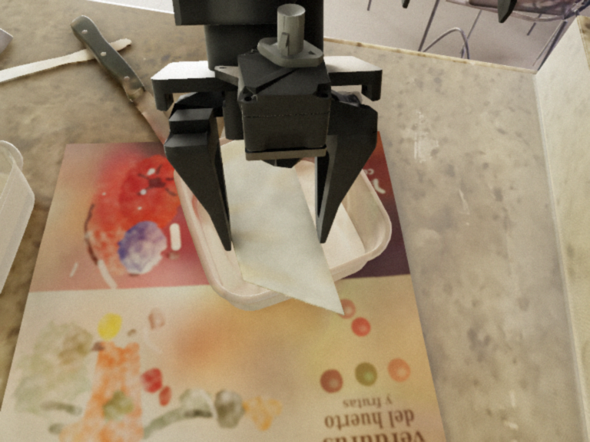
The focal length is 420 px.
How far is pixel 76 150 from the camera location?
37.7cm

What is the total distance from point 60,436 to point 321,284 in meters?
0.196

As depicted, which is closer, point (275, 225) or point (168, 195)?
point (275, 225)

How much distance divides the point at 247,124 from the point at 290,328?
219 mm

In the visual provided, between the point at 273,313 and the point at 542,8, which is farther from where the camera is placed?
the point at 542,8

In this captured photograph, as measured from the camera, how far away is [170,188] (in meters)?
0.362

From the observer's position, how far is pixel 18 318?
0.999 feet

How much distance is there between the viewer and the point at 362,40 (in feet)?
6.133

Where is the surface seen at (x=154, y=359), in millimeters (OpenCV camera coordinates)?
(-99, 97, 293)

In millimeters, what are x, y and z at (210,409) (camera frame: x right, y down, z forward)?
(-56, 126, 279)

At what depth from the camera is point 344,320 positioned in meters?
0.313

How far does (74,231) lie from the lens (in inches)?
13.25

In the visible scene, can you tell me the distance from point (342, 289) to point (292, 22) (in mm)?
242

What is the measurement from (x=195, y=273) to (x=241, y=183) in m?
0.092

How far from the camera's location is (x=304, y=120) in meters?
0.119

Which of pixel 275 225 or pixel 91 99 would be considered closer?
pixel 275 225

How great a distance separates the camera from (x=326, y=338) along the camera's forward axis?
306 millimetres
